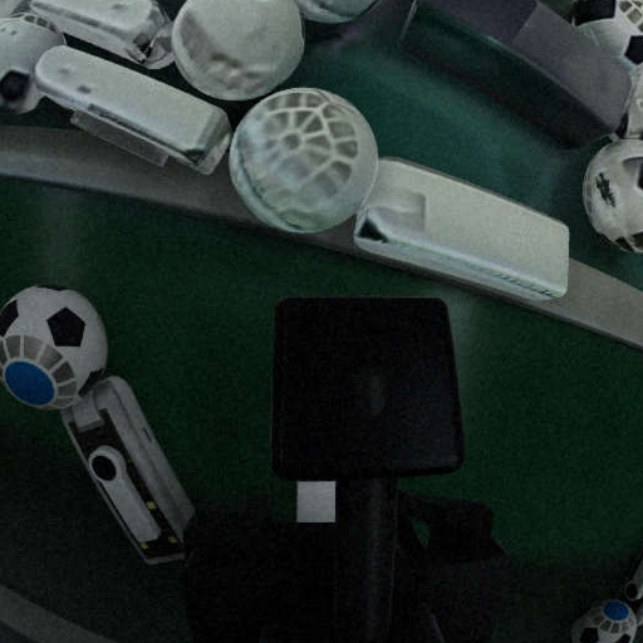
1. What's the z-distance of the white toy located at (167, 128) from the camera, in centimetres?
About 14.7 centimetres from the camera.
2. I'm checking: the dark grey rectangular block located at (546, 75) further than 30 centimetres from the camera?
no
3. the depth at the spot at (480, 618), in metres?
About 0.099 metres from the camera.
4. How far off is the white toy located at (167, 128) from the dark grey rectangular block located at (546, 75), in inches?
It comes to 7.0 inches.
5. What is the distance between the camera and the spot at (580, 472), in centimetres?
Depth: 21.9 centimetres.
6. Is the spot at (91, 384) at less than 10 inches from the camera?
yes
